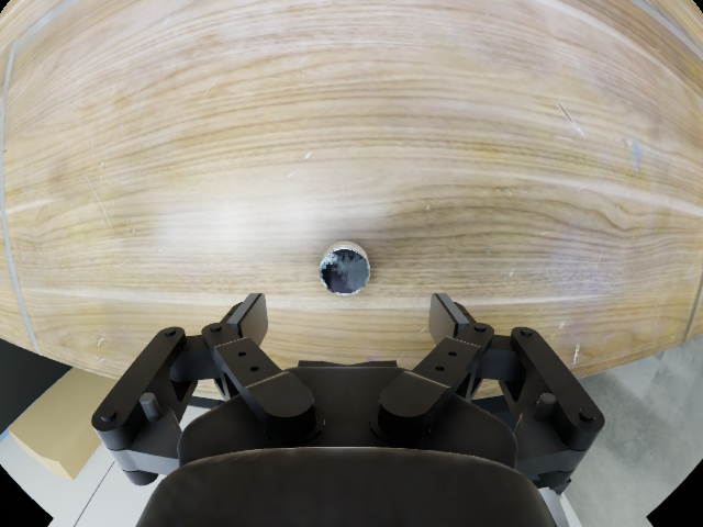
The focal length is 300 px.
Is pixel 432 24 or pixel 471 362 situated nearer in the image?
pixel 471 362

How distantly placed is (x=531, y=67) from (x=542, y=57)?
0.062ft

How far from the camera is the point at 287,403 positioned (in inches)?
2.30

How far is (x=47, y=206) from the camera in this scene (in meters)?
0.200

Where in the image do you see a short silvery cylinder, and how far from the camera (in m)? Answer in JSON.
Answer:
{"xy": [344, 270], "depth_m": 0.203}

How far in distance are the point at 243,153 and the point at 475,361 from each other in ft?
0.647

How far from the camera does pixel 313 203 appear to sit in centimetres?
20.8

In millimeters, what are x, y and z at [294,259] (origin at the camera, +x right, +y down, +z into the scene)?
(-42, -3, 220)

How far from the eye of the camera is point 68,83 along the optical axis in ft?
0.539

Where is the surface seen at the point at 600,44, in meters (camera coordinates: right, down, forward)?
(0.244, -0.215, 0.160)

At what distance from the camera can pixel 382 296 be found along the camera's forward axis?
0.229 meters

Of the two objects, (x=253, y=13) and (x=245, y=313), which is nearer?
(x=245, y=313)

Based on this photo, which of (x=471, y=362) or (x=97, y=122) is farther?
(x=97, y=122)

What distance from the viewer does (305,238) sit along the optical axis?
0.215 m

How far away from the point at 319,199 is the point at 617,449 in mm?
1058

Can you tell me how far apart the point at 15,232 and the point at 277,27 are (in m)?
0.407

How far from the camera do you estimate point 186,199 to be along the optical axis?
20.5 centimetres

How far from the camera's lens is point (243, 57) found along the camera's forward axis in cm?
17.5
